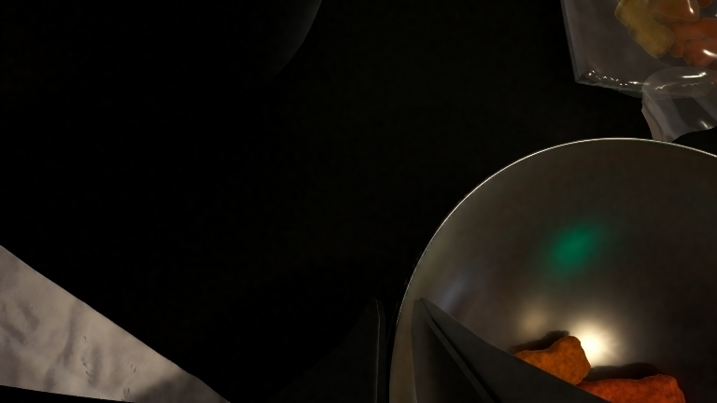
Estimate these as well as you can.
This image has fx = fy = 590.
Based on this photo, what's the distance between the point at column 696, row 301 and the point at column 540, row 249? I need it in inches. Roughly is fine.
2 inches
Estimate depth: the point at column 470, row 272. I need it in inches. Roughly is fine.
6 inches
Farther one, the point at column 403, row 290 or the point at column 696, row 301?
The point at column 696, row 301
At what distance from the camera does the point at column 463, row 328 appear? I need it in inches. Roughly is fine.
4 inches
